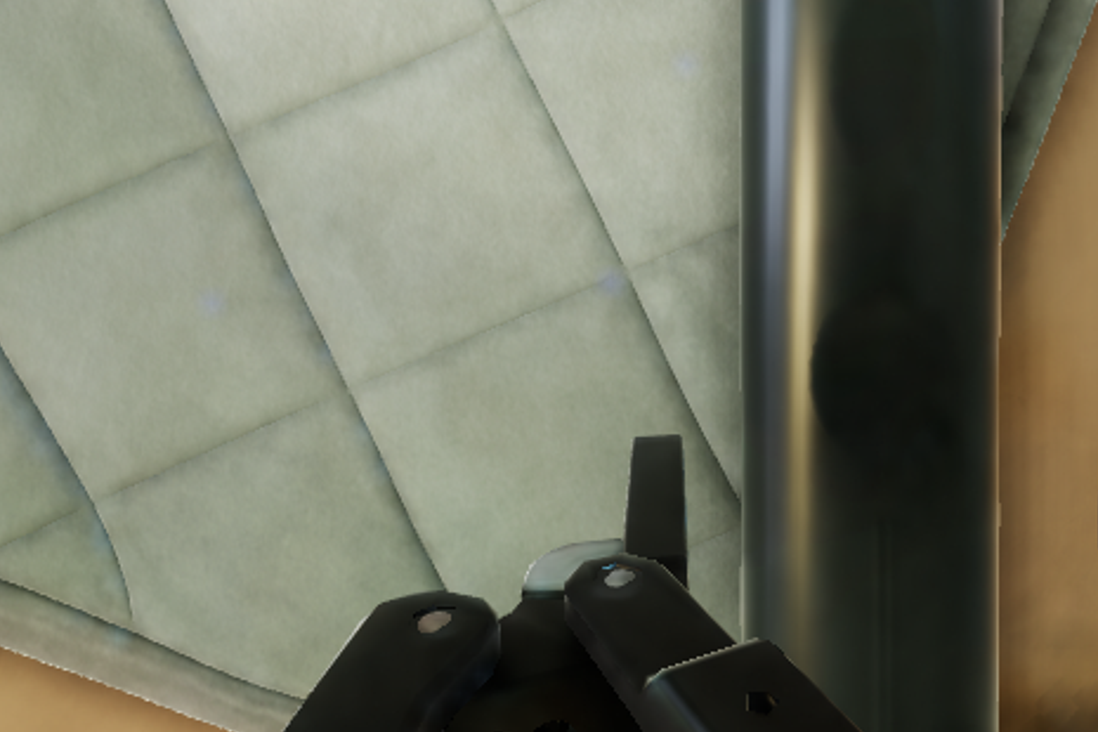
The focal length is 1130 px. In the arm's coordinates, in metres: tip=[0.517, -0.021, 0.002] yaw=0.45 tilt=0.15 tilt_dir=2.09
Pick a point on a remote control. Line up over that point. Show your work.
Remote control: at (829, 539)
Where the gripper would land: (877, 466)
Error right in the picture ≈ -0.008 m
Error up in the picture ≈ -0.012 m
Picture right, in the arm's axes = (cos(yaw), sin(yaw)) = (cos(0.45), sin(0.45)) = (0.900, 0.435)
Picture up, in the arm's axes = (-sin(yaw), cos(yaw)) = (-0.435, 0.900)
Move = error right × picture right + error up × picture up = -0.008 × (0.900, 0.435) + (-0.012) × (-0.435, 0.900) = (-0.002, -0.014) m
Goal = tip + move = (0.517, -0.021) + (-0.002, -0.014) = (0.515, -0.035) m
Length of the move = √((-0.002)² + (-0.014)²) = 0.014 m
Already lined up (within 0.02 m)? 0.014 < 0.02, so yes
